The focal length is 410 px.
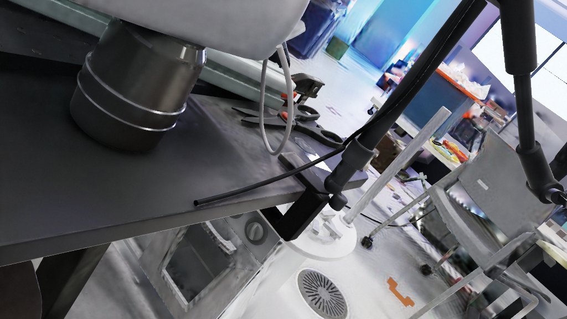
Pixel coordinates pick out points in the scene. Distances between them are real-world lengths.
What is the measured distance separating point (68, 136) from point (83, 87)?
3.1 cm

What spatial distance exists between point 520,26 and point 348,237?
27.76 inches

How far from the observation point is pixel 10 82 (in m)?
0.262

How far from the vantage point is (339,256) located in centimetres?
87.5

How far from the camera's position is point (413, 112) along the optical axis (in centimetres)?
206.8

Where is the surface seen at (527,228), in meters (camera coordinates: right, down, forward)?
(0.877, 0.247, 1.487)

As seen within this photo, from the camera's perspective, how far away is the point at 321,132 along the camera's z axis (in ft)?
1.818

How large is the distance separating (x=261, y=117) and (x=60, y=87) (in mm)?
177

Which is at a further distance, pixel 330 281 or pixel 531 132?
pixel 330 281

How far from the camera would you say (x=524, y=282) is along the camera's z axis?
164.2 cm

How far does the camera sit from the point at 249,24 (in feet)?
0.883

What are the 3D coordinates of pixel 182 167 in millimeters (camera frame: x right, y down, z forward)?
(-74, 6, 304)

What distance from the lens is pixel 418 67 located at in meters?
0.342

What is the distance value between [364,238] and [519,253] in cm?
71.3

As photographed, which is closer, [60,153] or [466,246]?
[60,153]

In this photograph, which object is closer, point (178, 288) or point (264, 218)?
point (264, 218)

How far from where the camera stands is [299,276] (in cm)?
153.0
